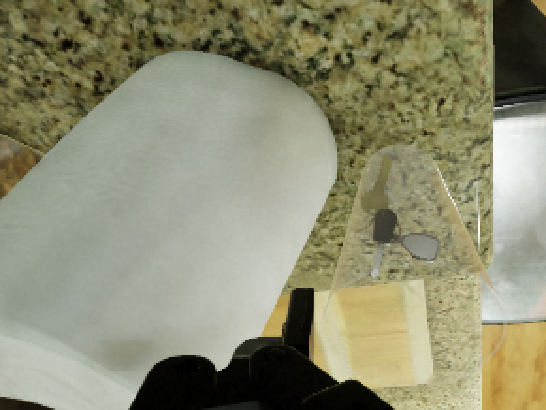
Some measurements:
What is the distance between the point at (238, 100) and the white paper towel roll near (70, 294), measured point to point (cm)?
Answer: 18.8 centimeters
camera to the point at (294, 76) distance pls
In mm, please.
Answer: 408 millimeters
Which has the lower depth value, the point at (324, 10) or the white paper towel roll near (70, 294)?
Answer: the white paper towel roll near (70, 294)
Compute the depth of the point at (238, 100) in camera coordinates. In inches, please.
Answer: 13.7 inches
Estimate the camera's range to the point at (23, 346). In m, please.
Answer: 0.189 meters
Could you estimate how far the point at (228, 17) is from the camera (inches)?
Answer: 15.5 inches
